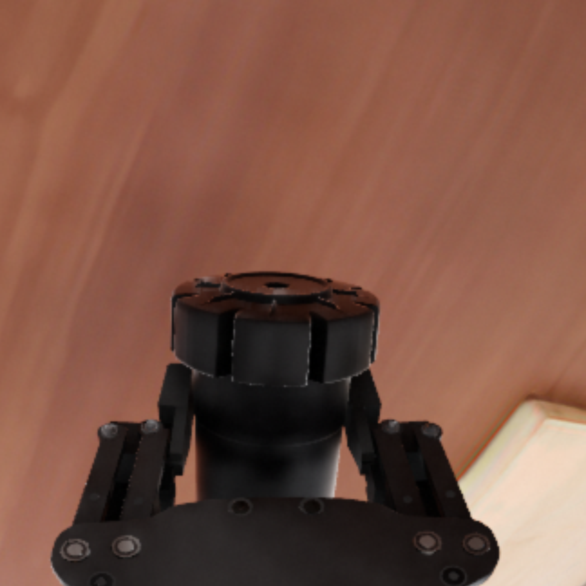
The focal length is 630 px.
Compared to the spot at x=160, y=518, how much farther from the lens is the spot at x=257, y=380?
roughly 2.0 centimetres
what is distance of the spot at x=321, y=102 to the camera
roughly 23.2 centimetres
What distance is the spot at x=210, y=344 from the camera at?
roughly 14.7 centimetres
what is distance of the spot at x=339, y=2 to the camera
roughly 21.2 centimetres
